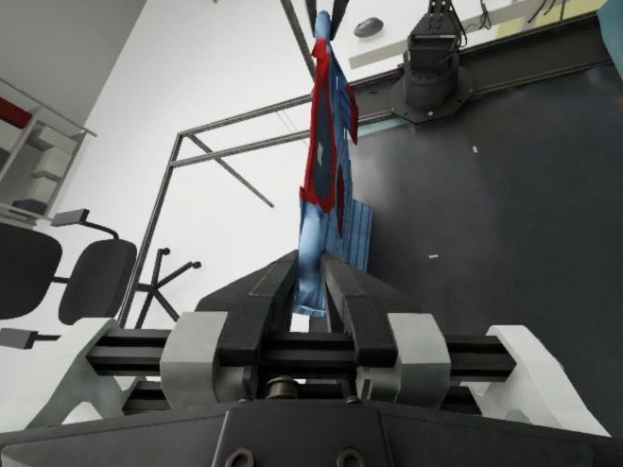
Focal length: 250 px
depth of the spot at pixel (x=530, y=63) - 613 mm
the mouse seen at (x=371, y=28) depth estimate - 865 mm
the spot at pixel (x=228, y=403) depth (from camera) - 51 mm
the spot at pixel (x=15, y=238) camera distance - 1296 mm
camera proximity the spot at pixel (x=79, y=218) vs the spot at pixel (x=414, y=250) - the spot at pixel (x=414, y=250)
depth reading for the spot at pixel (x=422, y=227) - 577 mm
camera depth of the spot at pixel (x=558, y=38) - 609 mm
